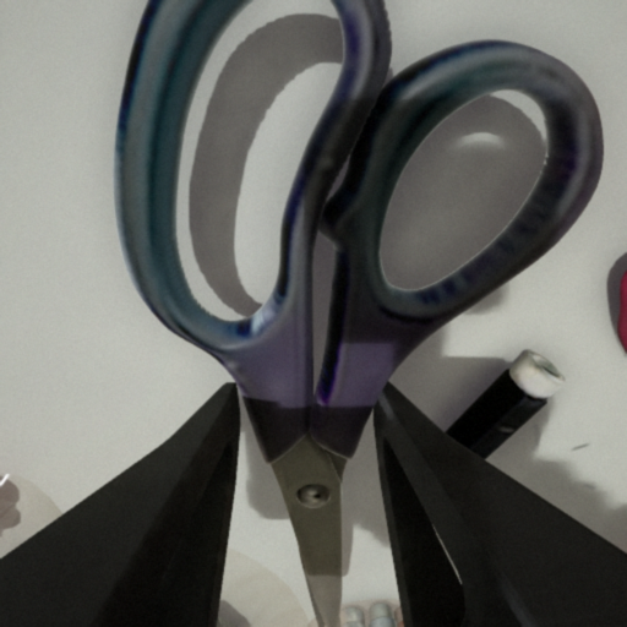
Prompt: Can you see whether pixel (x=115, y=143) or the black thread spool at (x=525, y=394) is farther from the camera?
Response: the black thread spool at (x=525, y=394)

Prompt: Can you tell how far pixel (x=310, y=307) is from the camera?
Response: 94 mm

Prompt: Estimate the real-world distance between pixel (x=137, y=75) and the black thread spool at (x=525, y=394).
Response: 129 mm

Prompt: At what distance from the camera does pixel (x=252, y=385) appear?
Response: 102 mm

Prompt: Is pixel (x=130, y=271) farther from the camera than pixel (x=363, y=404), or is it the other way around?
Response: pixel (x=363, y=404)

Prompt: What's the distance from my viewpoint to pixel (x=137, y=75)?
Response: 68 mm

